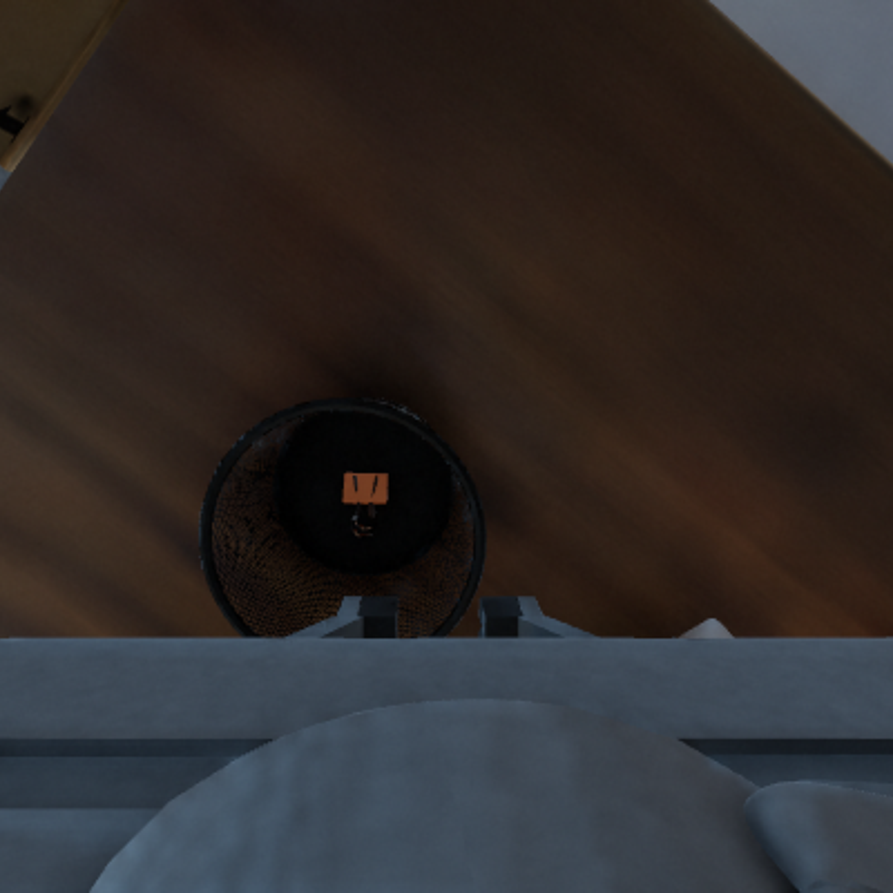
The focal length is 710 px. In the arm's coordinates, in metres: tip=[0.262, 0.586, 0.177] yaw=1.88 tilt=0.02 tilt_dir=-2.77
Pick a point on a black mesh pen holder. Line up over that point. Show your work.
Black mesh pen holder: at (331, 423)
Spot straight below the gripper: (431, 512)
Error right in the picture ≈ -0.045 m
Error up in the picture ≈ 0.041 m
Picture right, in the arm's axes = (cos(yaw), sin(yaw)) = (cos(1.88), sin(1.88)) = (-0.304, 0.953)
Picture up, in the arm's axes = (-sin(yaw), cos(yaw)) = (-0.953, -0.304)
Move = error right × picture right + error up × picture up = -0.045 × (-0.304, 0.953) + 0.041 × (-0.953, -0.304) = (-0.025, -0.055) m
New position = tip + move = (0.262, 0.586) + (-0.025, -0.055) = (0.237, 0.531) m
Distance to move = √((-0.025)² + (-0.055)²) = 0.060 m
Already lined up (within 0.02 m)? 0.060 ≥ 0.02, so no
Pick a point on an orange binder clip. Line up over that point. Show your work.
Orange binder clip: at (373, 492)
Spot straight below the gripper: (431, 512)
Error right in the picture ≈ -0.026 m
Error up in the picture ≈ 0.010 m
Picture right, in the arm's axes = (cos(yaw), sin(yaw)) = (cos(1.88), sin(1.88)) = (-0.304, 0.953)
Picture up, in the arm's axes = (-sin(yaw), cos(yaw)) = (-0.953, -0.304)
Move = error right × picture right + error up × picture up = -0.026 × (-0.304, 0.953) + 0.010 × (-0.953, -0.304) = (-0.002, -0.028) m
New position = tip + move = (0.262, 0.586) + (-0.002, -0.028) = (0.260, 0.558) m
Distance to move = √((-0.002)² + (-0.028)²) = 0.028 m
Already lined up (within 0.02 m)? 0.028 ≥ 0.02, so no
